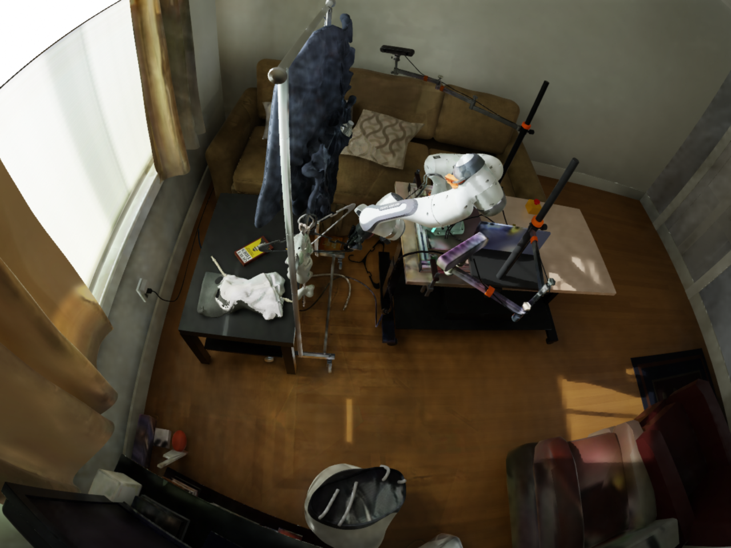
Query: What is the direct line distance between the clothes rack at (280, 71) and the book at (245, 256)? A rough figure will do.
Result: About 1.3 m
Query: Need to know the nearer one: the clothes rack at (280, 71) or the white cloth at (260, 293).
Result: The clothes rack
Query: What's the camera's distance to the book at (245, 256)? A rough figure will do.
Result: About 1.8 m
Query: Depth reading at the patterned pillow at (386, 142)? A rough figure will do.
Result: About 2.2 m
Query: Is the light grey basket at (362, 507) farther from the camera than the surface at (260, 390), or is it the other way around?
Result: The surface at (260, 390)
